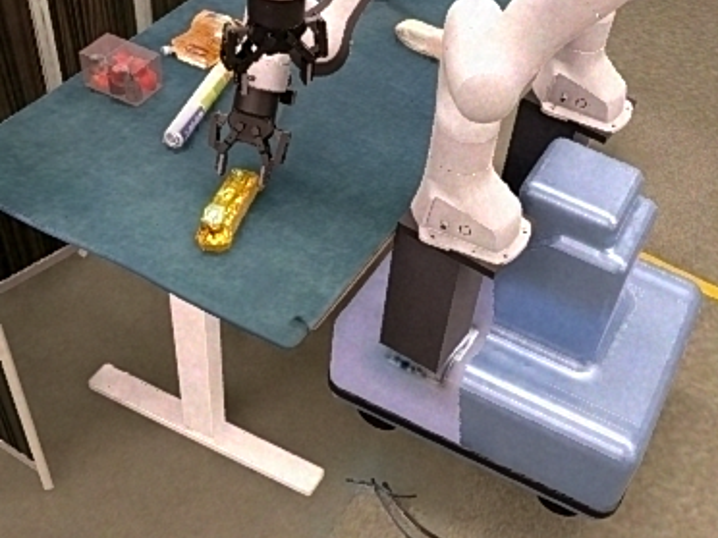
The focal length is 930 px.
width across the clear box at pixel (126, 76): 0.1 metres
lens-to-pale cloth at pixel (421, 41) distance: 2.1 metres
